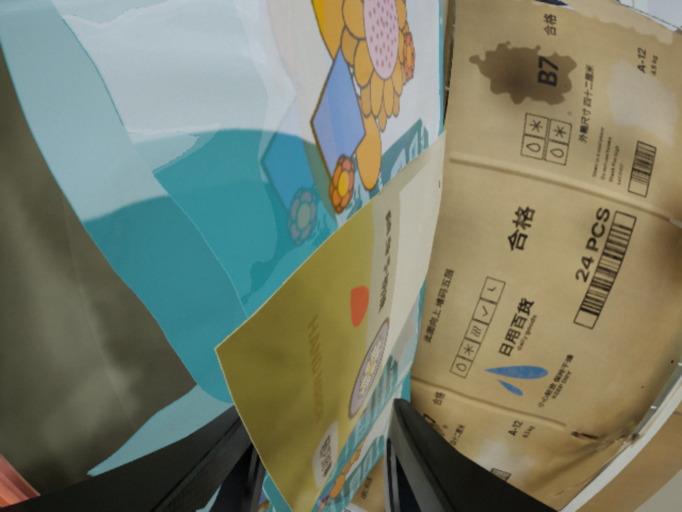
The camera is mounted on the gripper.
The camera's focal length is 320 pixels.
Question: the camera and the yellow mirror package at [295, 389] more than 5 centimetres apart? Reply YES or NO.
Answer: YES.

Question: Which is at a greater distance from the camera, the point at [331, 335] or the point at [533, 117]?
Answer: Seen from the camera, of the point at [331, 335] and the point at [533, 117] the further one is the point at [533, 117].

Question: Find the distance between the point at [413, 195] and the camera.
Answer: The distance between the lens and the point at [413, 195] is 13.5 centimetres.

